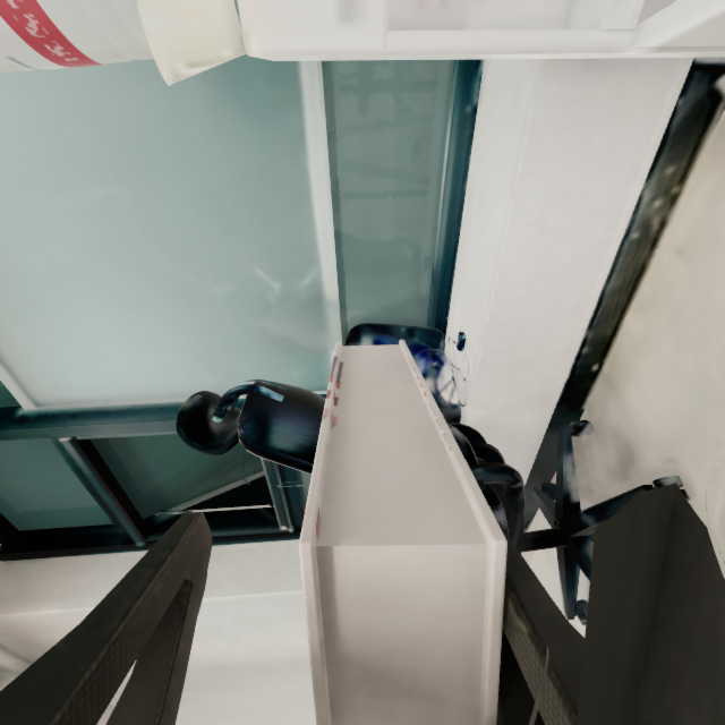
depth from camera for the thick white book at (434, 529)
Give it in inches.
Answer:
I'd estimate 3.3in.
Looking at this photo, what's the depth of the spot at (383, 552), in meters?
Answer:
0.081m from the camera.
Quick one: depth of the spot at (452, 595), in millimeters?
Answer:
That's 83mm.
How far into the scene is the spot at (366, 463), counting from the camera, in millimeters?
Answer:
Looks like 110mm.
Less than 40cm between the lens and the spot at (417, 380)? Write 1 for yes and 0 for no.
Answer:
1
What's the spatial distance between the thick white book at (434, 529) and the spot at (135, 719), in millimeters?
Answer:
About 76mm apart.
